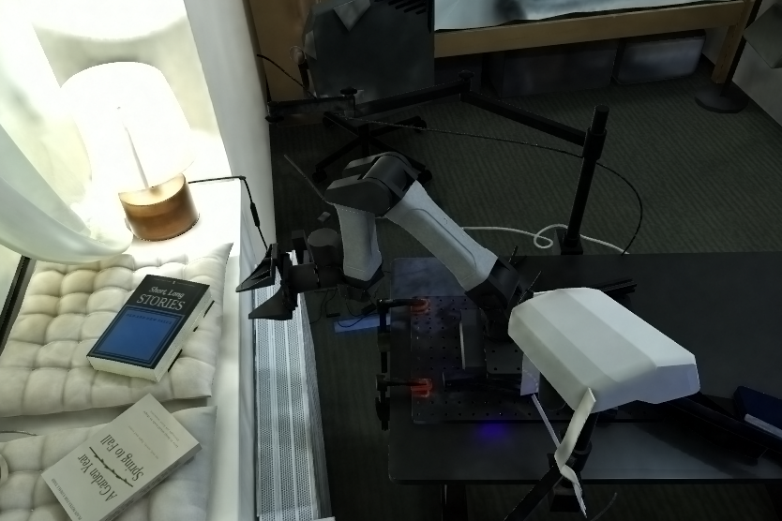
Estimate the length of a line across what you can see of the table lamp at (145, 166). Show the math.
Physical span ~ 39.4 cm
Edge pixels: (112, 62), (168, 239)
Span in pixels = sqrt((168 - 112)**2 + (239 - 62)**2) = 186 px
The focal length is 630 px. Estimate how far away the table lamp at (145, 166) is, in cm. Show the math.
Distance from the camera = focal length * physical span / span in pixels = 630 * 39.4 / 186 = 133.5 cm
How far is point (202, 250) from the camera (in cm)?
138.1
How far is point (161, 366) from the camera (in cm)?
114.5
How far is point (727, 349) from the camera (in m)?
1.22
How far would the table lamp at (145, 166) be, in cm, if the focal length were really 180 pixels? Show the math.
Distance from the camera = focal length * physical span / span in pixels = 180 * 39.4 / 186 = 38.1 cm
